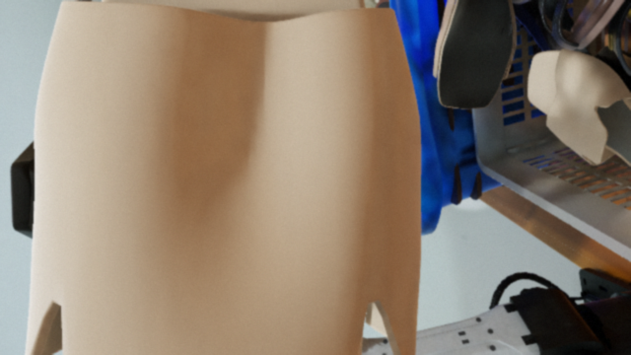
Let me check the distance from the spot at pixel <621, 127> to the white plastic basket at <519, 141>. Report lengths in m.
approximately 0.156 meters
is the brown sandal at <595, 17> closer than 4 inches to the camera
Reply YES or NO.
NO
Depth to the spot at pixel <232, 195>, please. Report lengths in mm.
approximately 70 millimeters
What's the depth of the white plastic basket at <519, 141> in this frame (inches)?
approximately 19.3 inches
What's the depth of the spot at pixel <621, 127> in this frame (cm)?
approximately 33.6 centimeters
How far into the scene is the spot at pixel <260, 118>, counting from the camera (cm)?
approximately 8.1 centimeters
